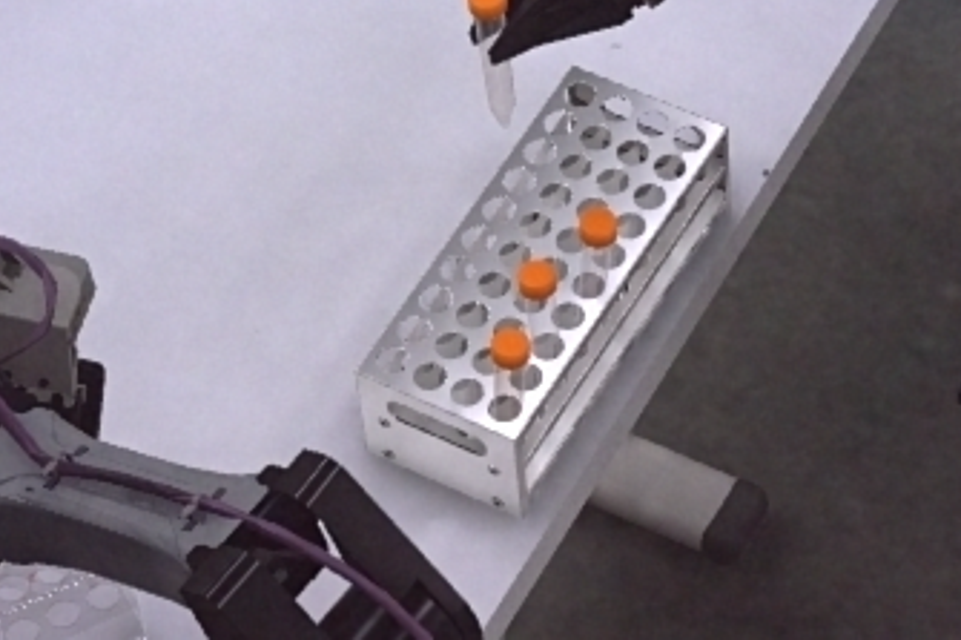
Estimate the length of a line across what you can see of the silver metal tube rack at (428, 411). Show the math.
Physical size ~ 11.9 cm
Edges: (456, 227), (630, 344)
Apparent size = sqrt((630 - 456)**2 + (344 - 227)**2) = 210 px
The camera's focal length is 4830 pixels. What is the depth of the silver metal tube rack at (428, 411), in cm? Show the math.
Depth = focal length * physical size / apparent size = 4830 * 11.9 / 210 = 273.7 cm
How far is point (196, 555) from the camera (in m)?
2.143
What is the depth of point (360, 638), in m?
2.153
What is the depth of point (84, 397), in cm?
244.1
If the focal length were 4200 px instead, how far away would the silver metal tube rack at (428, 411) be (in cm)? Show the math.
Depth = focal length * physical size / apparent size = 4200 * 11.9 / 210 = 238.0 cm
